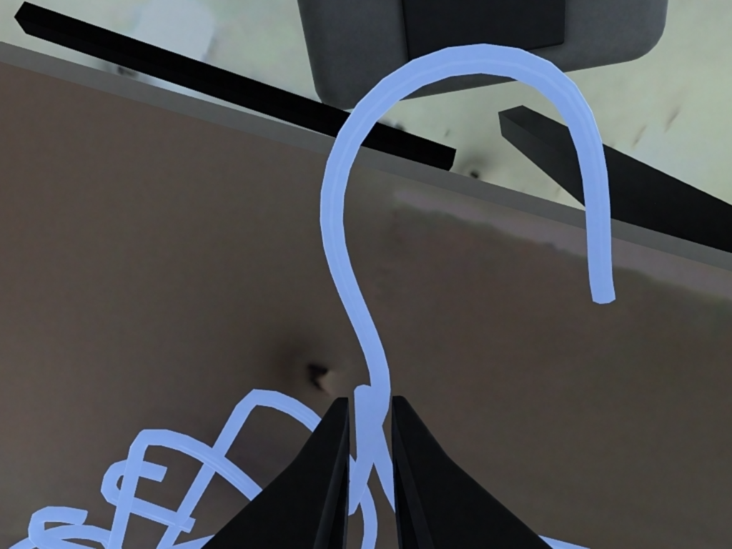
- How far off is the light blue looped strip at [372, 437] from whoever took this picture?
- 11.1 cm
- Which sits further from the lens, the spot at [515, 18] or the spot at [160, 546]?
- the spot at [515, 18]
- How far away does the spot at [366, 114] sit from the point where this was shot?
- 7.9 cm
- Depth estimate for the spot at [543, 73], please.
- 7.6 cm
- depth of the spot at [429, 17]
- 56.4 cm
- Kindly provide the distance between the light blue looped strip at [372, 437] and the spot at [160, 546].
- 10.8 cm
